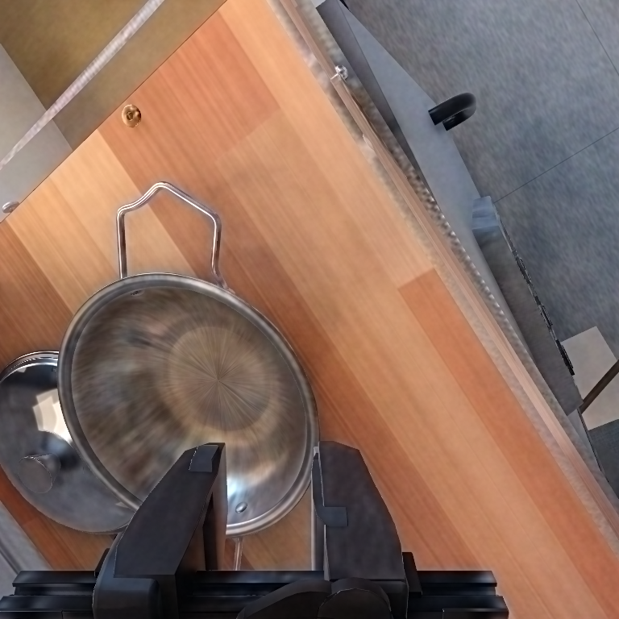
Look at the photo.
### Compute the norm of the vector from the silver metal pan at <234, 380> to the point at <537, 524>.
roughly 4.6 inches

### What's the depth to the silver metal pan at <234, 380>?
roughly 7.7 inches

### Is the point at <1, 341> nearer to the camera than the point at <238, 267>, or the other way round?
the point at <238, 267>

